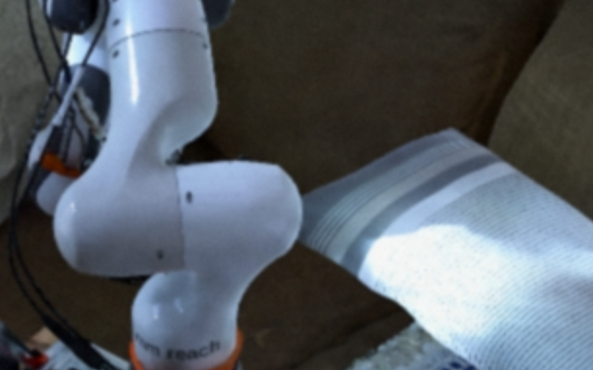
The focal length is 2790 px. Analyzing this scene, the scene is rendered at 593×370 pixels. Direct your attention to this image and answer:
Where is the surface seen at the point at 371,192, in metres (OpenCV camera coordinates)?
(0.093, 0.010, 3.460)

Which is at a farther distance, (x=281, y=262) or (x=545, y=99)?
(x=281, y=262)

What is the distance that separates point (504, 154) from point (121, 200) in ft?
3.082

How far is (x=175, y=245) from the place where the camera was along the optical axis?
9.392ft

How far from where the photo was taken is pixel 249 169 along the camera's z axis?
288.8 centimetres

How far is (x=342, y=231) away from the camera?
3.425 metres

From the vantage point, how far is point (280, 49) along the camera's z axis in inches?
153.42

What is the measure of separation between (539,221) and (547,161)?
0.193m

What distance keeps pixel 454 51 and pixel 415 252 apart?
467 millimetres

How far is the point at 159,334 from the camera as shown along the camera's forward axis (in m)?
2.945

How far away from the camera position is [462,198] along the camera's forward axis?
3.457 meters

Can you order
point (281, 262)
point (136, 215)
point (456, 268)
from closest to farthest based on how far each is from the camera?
point (136, 215) → point (456, 268) → point (281, 262)

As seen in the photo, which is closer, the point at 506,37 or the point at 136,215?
the point at 136,215

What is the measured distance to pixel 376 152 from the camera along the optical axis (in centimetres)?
382.8

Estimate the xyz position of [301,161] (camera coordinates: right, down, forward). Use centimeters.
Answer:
(0.7, -3.3, 392.4)

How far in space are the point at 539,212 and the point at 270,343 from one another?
461 millimetres

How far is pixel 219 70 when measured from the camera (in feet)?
13.070
